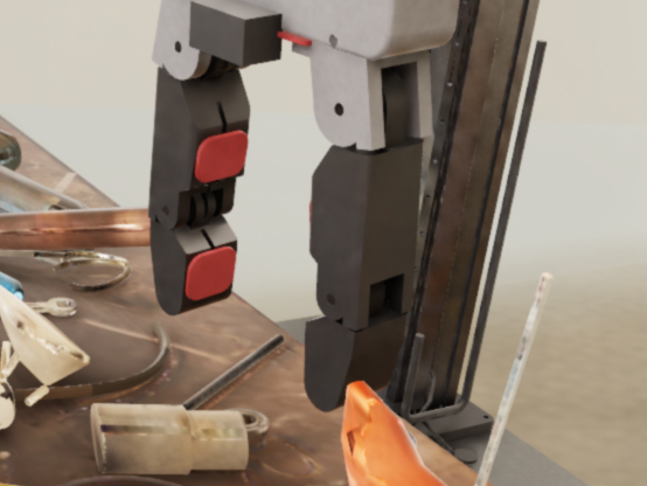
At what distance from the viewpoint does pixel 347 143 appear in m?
0.588

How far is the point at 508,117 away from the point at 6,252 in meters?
0.654

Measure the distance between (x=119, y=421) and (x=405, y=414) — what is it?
74.0 cm

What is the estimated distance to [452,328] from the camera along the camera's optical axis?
1.445 m

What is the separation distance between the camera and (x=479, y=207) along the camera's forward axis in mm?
1396

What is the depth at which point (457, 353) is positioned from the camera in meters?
1.465

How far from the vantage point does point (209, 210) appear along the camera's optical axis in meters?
0.716

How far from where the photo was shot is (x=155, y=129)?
0.696 metres

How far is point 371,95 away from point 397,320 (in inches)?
4.86

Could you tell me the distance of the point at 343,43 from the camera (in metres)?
0.573

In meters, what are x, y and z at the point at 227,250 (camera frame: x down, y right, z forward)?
(0.004, -0.055, 0.723)

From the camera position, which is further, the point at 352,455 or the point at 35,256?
the point at 35,256

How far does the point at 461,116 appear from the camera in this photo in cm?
128.7

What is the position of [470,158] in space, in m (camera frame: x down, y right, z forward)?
(-0.086, 0.149, 1.316)

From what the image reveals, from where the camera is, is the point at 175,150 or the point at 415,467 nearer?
the point at 415,467

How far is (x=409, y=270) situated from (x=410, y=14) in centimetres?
13.4

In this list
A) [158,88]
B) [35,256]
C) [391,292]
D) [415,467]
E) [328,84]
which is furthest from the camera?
[35,256]
